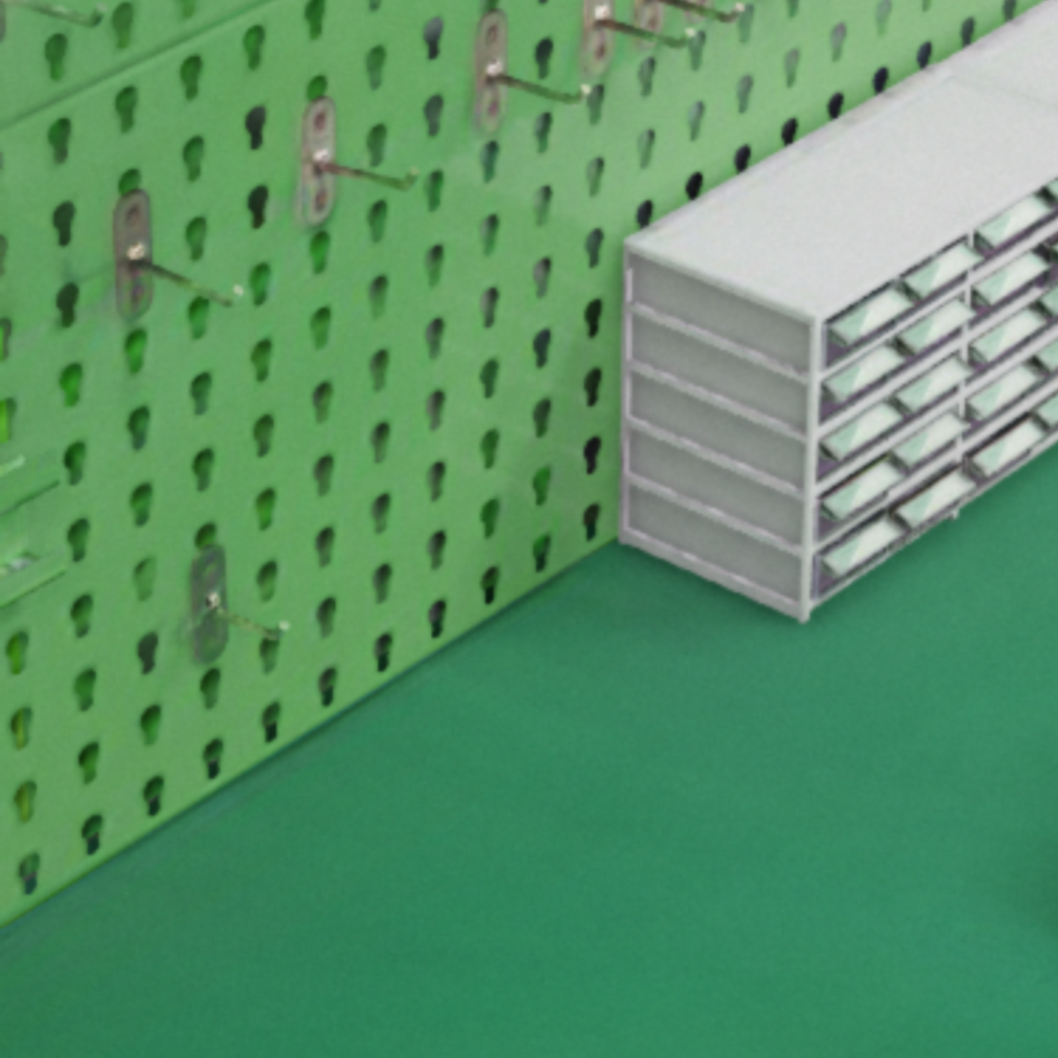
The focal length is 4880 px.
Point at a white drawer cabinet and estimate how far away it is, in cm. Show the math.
Position in the image: (768, 399)
Endpoints: (751, 166), (977, 496)
Size in pixels = sqrt((977 - 751)**2 + (496 - 166)**2) = 400 px
Real size ~ 26.1 cm
Depth = focal length * real size / size in pixels = 4880 * 26.1 / 400 = 318.4 cm
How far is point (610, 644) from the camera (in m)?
3.064
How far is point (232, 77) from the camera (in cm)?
269.1
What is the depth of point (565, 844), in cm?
287.6
